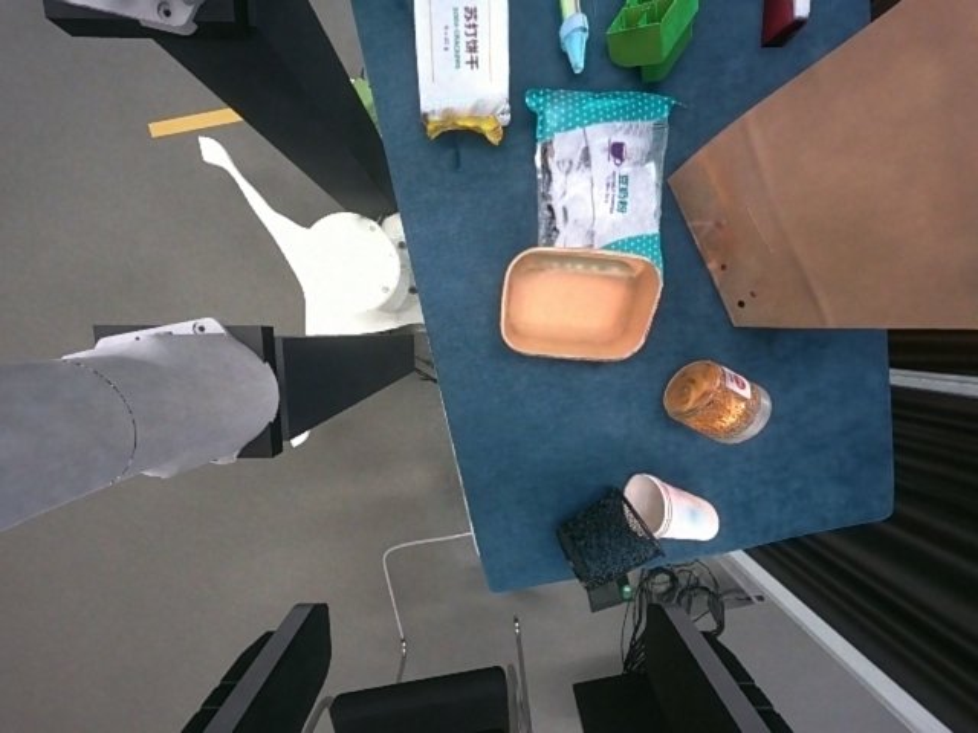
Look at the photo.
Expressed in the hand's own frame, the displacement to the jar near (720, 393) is 10 inches right, 1 inch up and 9 inches forward.
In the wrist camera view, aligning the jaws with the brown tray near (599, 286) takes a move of 5 inches right and 5 inches up.
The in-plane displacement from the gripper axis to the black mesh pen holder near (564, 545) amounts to 4 inches right and 7 inches down.
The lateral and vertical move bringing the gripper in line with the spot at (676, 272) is 10 inches right and 6 inches up.
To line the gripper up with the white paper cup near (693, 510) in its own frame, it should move 10 inches right and 5 inches down.
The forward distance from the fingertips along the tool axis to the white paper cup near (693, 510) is 10 inches.
